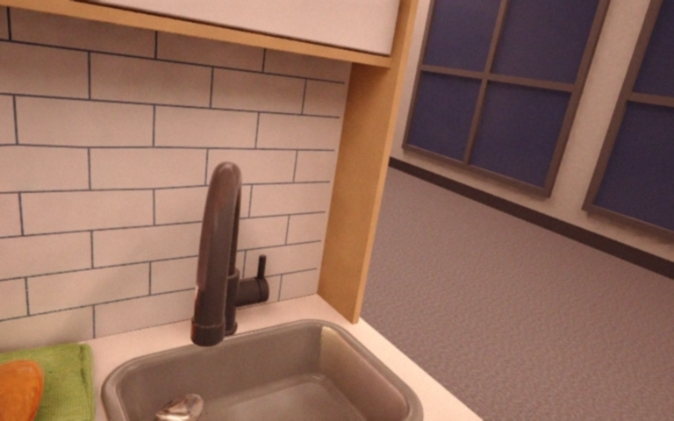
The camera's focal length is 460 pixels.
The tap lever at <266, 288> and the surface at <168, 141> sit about 17.8 centimetres from each other.
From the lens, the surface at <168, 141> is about 41.1 centimetres away.
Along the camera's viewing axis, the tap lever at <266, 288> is 48.1 centimetres out.
